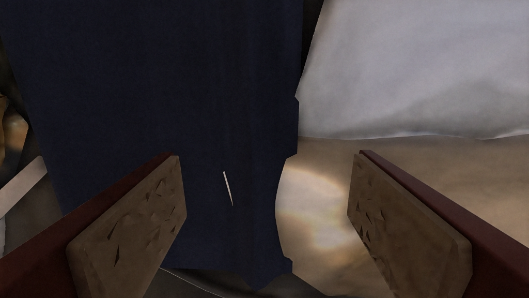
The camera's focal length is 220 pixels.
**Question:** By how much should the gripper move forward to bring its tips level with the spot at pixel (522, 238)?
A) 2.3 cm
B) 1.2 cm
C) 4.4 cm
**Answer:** A

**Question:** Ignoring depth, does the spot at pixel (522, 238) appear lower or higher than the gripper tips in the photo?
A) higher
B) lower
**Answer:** B

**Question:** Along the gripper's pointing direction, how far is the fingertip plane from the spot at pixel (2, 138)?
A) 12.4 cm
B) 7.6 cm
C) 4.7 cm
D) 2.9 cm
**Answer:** C

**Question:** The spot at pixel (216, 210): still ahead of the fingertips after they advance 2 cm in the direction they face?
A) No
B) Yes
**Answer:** B

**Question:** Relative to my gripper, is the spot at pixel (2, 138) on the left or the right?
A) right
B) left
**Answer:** B

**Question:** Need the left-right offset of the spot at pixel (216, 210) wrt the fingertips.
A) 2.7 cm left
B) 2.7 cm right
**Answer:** A

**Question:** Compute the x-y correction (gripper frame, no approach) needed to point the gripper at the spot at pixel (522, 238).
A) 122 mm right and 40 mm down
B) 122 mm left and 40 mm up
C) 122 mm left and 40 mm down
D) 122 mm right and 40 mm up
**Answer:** A

